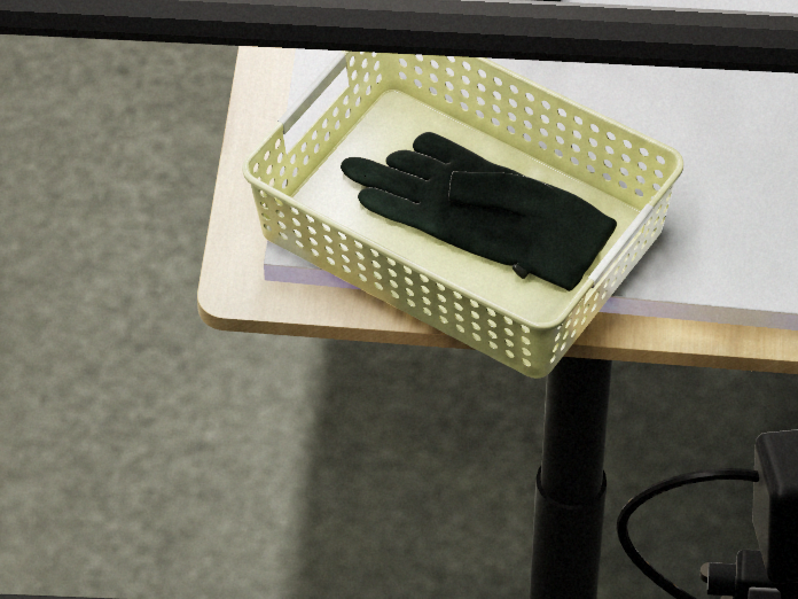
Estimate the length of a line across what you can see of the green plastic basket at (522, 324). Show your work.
True span ≈ 29.2 cm
Edge pixels: (294, 102), (627, 276)
Span in pixels = sqrt((627 - 294)^2 + (276 - 102)^2) = 376 px
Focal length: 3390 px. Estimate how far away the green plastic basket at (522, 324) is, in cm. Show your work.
Depth = focal length * true span / span in pixels = 3390 * 29.2 / 376 = 263.3 cm
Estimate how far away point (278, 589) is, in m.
3.19
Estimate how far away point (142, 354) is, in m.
3.36
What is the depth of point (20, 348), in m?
3.37
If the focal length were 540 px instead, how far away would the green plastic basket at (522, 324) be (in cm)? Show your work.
Depth = focal length * true span / span in pixels = 540 * 29.2 / 376 = 41.9 cm
